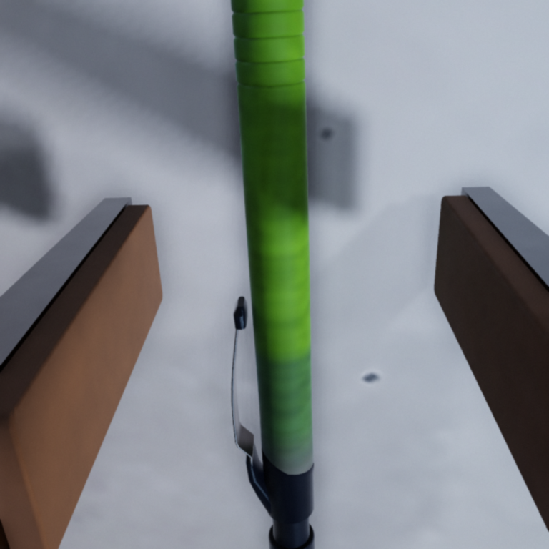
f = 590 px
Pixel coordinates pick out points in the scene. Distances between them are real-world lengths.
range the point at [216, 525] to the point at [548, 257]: 3.8 inches
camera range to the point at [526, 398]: 2.1 inches
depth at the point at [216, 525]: 5.0 inches
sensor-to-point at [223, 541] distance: 5.1 inches
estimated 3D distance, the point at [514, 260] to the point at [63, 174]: 2.7 inches
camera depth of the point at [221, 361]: 4.3 inches
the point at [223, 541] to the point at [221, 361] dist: 1.8 inches
